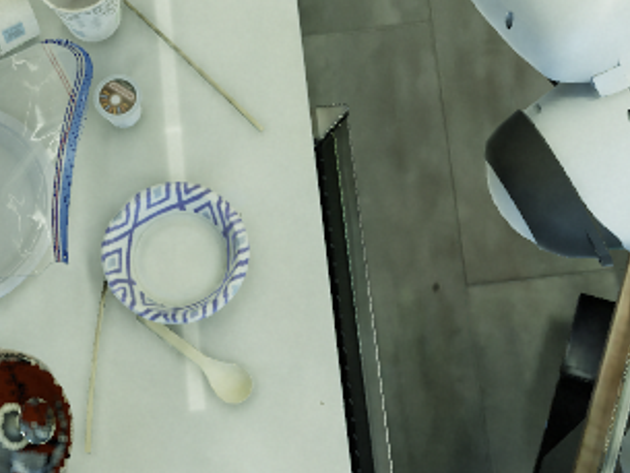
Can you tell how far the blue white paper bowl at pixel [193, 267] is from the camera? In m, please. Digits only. 1.57
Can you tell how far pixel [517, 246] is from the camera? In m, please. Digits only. 2.45
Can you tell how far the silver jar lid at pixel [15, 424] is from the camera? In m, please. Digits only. 1.36
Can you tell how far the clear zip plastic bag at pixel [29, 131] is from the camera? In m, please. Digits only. 1.51
